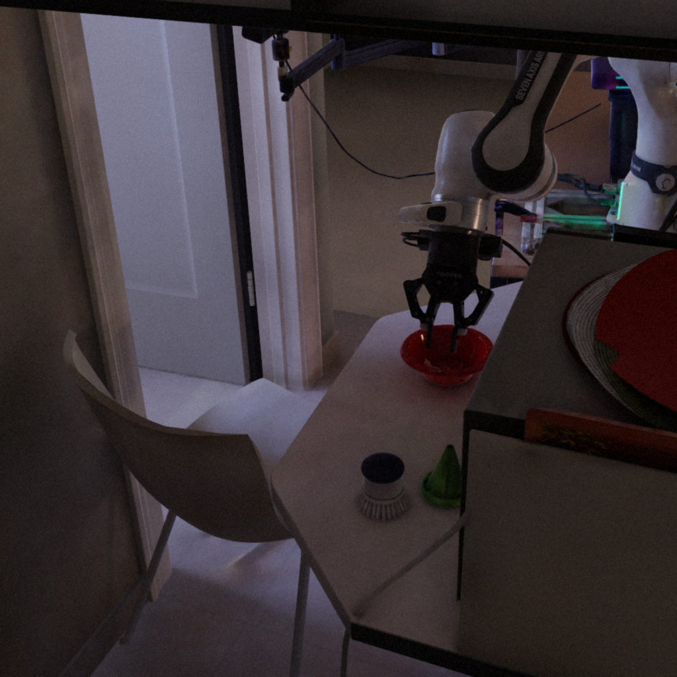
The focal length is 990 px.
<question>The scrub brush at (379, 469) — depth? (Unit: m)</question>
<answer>roughly 1.30 m</answer>
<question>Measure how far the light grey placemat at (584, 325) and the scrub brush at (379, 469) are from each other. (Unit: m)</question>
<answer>roughly 0.34 m</answer>
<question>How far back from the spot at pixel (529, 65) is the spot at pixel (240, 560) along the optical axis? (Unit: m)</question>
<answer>roughly 0.92 m</answer>
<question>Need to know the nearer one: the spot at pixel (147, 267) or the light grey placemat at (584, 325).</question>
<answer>the light grey placemat at (584, 325)</answer>
